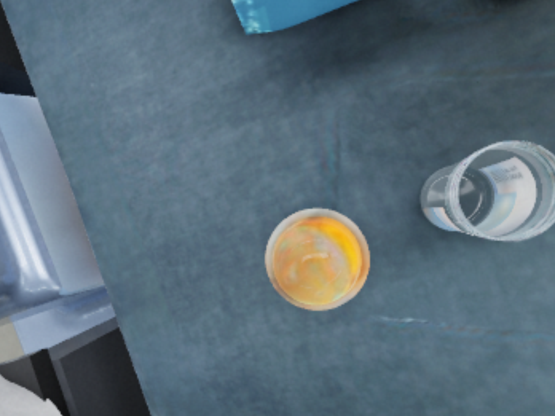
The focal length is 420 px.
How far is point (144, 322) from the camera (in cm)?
41.1
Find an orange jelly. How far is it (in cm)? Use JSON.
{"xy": [308, 252], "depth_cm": 31.8}
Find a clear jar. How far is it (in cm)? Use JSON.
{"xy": [530, 185], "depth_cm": 26.1}
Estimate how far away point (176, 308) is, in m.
0.403
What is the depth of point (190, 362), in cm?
40.3
